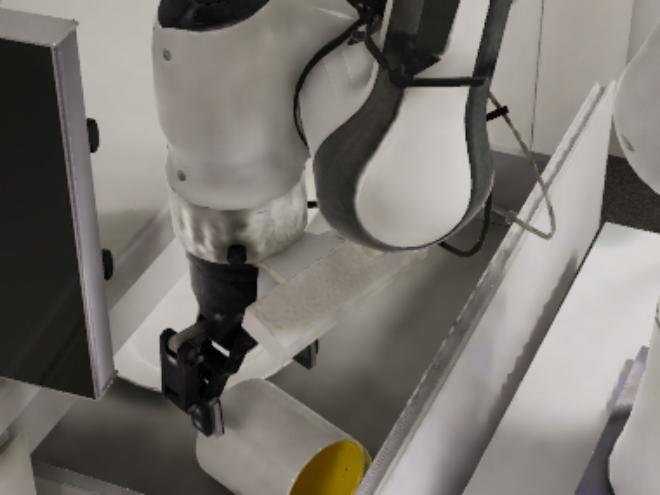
What's the depth to the point at (x=398, y=292)?
[A] 299 cm [B] 136 cm
[B] 136 cm
Please report the distance between the lens and the point at (x=212, y=421).
[A] 234 cm [B] 515 cm [C] 107 cm
[C] 107 cm
Depth to the point at (x=129, y=191), please.
[A] 113 cm [B] 64 cm
[A] 113 cm
